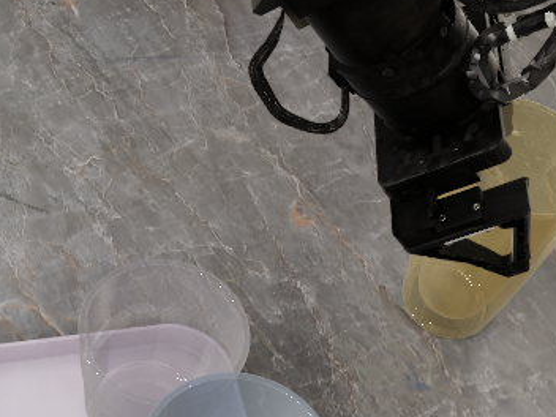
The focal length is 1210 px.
What is the depth value of the surface at (105, 261)?
A: 724 mm
B: 208 mm
C: 388 mm
D: 1350 mm
Answer:
A
How far into the scene is the surface at (499, 202), counting from the camera?
A: 586 mm
B: 845 mm
Answer:
A
How far is the surface at (259, 136) from me, looking through this camera?
A: 114 mm
B: 809 mm
C: 219 mm
D: 421 mm
Answer:
B
which one closer to camera, the surface at (345, 108) or the surface at (112, 84)?
A: the surface at (112, 84)
B: the surface at (345, 108)
Answer:
B
Is the surface at (33, 195) in excess of 300 mm from the lens?
A: No
B: Yes
Answer:
B
How far into the scene is the surface at (490, 209), counting from the camera?
A: 166 mm
B: 586 mm
C: 312 mm
D: 89 mm
Answer:
B
